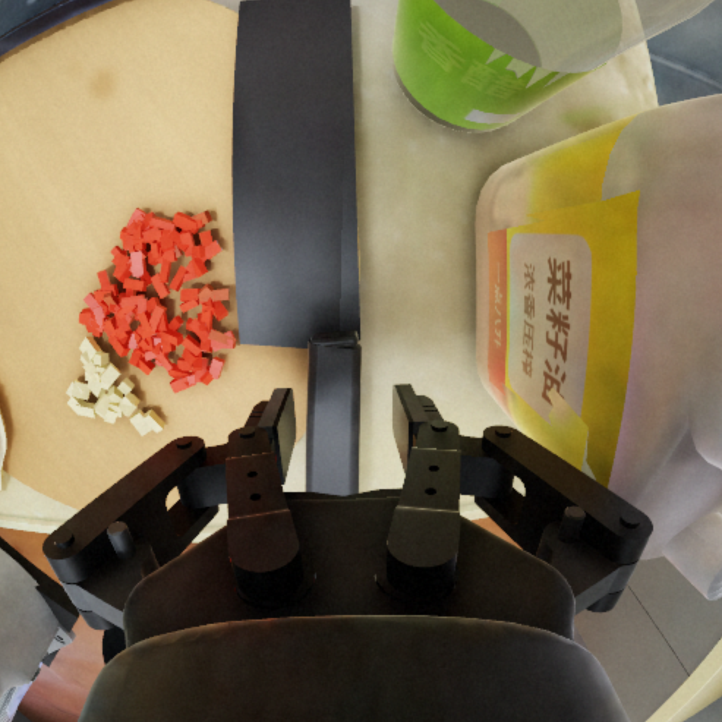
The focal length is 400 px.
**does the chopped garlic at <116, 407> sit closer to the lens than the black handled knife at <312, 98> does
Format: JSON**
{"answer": false}

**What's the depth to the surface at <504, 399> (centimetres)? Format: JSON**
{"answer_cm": 17.3}

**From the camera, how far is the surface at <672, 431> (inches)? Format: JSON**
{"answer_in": 2.7}

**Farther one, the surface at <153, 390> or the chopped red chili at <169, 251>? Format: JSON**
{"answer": "surface at <153, 390>"}

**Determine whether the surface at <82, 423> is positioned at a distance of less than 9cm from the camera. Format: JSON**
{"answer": false}

